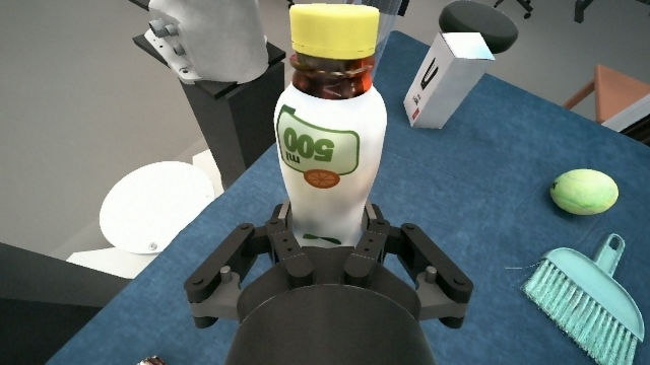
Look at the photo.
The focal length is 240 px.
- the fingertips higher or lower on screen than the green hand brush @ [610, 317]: Higher.
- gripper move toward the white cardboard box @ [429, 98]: Right: 15.5 cm; up: 8.1 cm; forward: 20.1 cm.
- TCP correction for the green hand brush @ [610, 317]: Right: 33.7 cm; down: 15.7 cm.
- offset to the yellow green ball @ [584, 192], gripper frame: Right: 34.9 cm; down: 3.5 cm; forward: 11.4 cm.
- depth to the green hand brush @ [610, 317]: 28.6 cm.
